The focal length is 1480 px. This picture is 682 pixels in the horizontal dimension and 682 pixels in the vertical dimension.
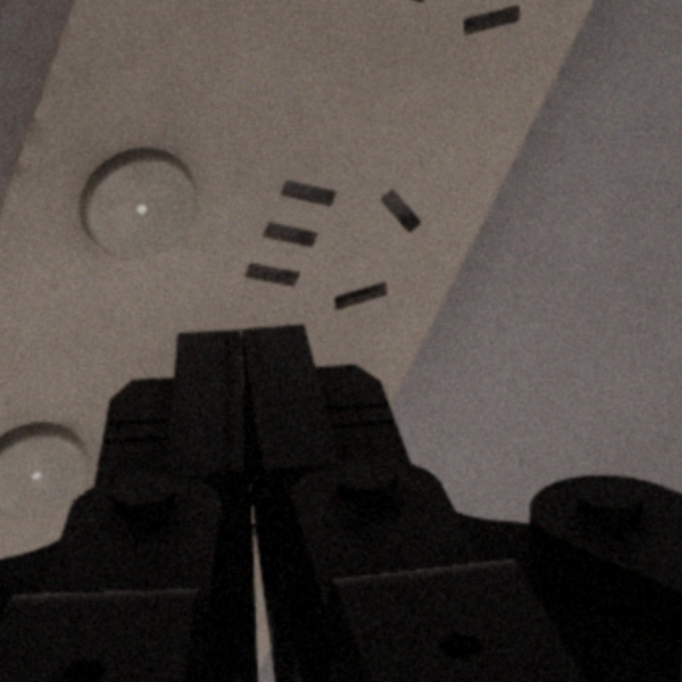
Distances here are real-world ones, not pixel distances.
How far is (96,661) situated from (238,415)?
49 mm

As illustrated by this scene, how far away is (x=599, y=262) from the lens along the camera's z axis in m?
0.261

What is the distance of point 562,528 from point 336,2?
0.089 metres

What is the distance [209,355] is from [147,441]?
0.012 meters

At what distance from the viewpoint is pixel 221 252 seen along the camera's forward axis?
19.3 cm

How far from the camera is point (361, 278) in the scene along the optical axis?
20.4cm

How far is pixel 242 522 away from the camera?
0.126 meters

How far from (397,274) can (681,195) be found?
0.247 feet

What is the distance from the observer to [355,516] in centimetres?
11.4

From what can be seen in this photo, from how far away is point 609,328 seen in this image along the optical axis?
0.271 m

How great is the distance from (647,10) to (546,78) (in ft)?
0.156

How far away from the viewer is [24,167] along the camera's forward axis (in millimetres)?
176

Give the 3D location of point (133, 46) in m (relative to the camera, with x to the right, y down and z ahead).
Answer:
(-0.025, -0.035, 0.173)

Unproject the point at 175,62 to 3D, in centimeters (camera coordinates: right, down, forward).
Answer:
(-2.0, -3.4, 17.6)

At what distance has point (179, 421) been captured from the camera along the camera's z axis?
0.134m

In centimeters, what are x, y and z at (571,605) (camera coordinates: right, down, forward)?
(1.7, 1.9, 11.1)

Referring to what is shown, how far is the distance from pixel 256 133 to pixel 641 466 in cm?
13.9

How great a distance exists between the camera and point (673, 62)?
0.243 m
